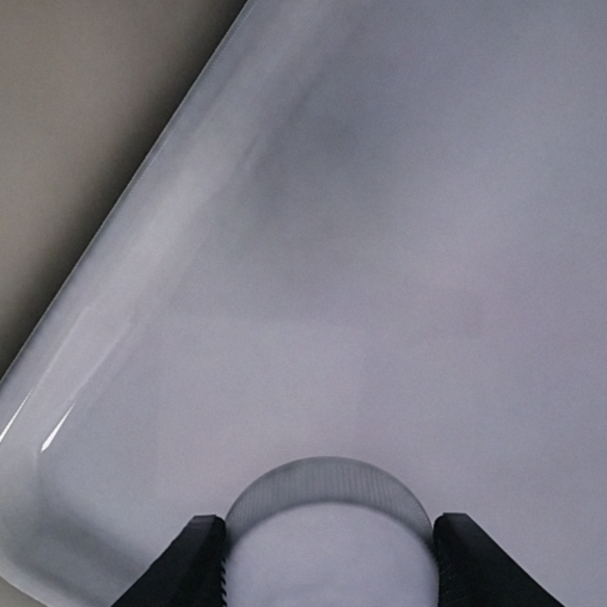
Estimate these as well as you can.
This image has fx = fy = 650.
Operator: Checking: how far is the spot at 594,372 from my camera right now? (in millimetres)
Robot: Approximately 164mm.
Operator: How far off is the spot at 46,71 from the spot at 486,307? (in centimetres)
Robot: approx 11.6cm
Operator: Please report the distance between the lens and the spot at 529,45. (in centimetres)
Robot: Somewhere near 14.6cm.
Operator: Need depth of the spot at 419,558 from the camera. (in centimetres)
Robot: Approximately 10.9cm.
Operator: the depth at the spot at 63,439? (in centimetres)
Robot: About 16.4cm.
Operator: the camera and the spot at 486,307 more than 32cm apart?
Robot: No.
